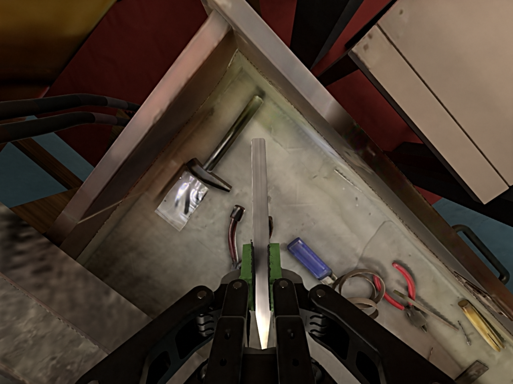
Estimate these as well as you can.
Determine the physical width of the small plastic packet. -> 4.2 cm.
